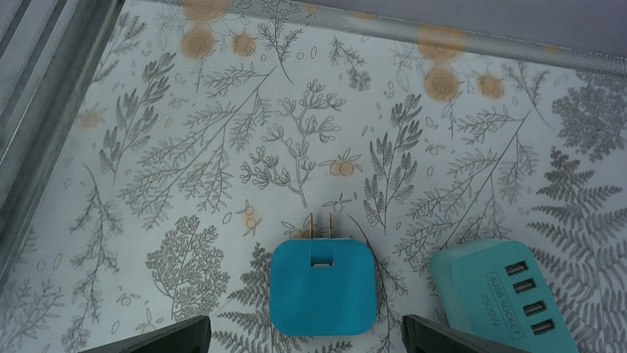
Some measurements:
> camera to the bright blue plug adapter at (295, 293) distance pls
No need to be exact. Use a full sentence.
From the viewpoint of this photo, the bright blue plug adapter at (295, 293) is 6 in away.
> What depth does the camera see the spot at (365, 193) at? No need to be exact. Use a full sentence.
The depth of the spot at (365, 193) is 7 in.
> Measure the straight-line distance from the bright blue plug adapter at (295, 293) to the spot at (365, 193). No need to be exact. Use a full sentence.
The spot at (365, 193) lies at a distance from the bright blue plug adapter at (295, 293) of about 3 in.
